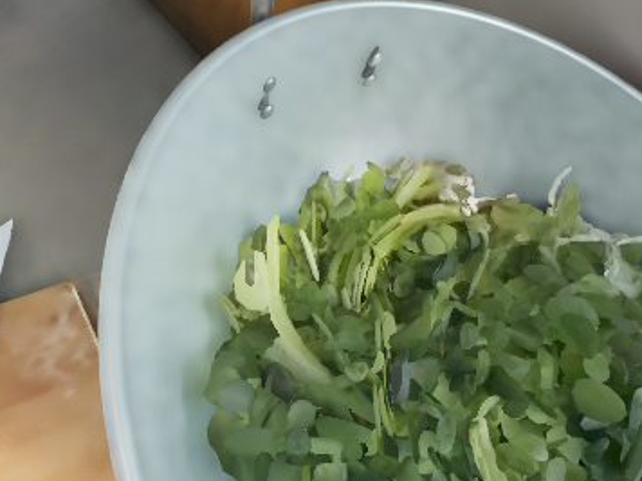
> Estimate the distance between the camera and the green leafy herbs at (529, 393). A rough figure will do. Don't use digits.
Nine inches
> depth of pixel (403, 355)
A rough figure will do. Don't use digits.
Eight inches
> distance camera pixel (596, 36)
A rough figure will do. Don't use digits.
Twelve inches
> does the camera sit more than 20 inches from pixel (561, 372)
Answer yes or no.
No
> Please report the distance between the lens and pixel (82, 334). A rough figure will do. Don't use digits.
Ten inches
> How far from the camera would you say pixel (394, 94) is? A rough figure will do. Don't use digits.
Eleven inches
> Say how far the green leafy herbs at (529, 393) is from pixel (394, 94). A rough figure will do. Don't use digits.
Seven inches
